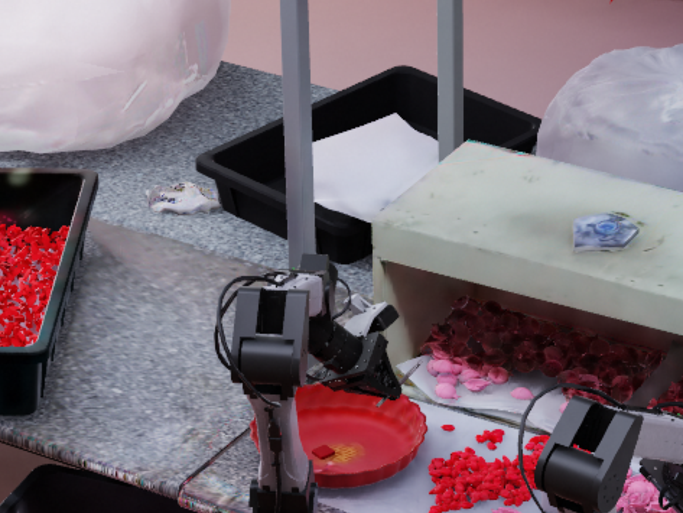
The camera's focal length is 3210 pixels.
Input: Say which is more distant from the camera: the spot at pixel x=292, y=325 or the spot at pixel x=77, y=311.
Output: The spot at pixel x=77, y=311.
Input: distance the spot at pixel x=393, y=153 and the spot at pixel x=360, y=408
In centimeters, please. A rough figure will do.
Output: 61 centimeters.
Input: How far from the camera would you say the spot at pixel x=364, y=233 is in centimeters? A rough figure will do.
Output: 509 centimeters.
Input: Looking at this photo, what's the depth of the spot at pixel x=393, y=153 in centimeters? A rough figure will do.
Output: 517 centimeters.
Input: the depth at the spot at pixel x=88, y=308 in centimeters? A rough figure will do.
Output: 500 centimeters.
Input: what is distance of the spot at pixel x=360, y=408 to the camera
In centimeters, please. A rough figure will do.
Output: 469 centimeters.
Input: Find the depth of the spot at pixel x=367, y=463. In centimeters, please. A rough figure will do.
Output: 458 centimeters.
